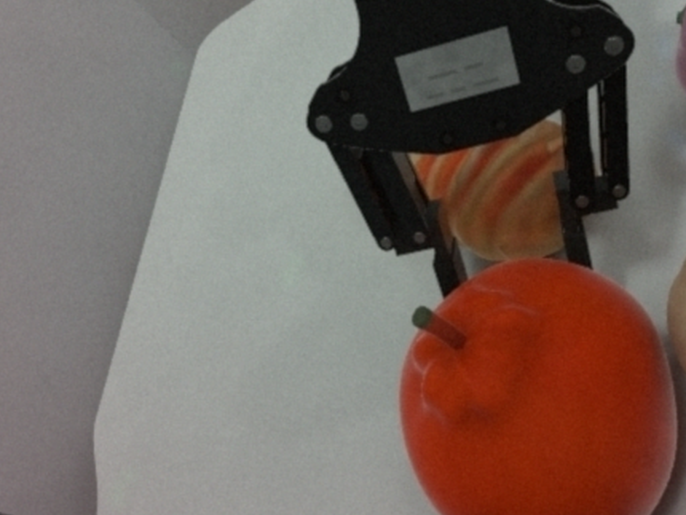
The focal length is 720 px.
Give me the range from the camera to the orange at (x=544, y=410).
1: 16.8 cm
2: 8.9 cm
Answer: 1
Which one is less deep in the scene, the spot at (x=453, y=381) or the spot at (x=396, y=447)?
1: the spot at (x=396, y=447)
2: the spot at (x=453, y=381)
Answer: 2
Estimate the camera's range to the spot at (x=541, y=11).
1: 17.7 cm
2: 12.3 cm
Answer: 1
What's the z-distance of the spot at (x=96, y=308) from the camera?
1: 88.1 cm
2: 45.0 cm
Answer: 2
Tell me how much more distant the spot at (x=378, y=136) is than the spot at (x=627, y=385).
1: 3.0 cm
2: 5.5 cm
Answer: 1
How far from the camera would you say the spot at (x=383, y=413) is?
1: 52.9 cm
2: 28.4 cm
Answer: 2
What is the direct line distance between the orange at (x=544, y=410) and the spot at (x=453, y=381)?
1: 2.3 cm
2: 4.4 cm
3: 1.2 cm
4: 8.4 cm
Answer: 1
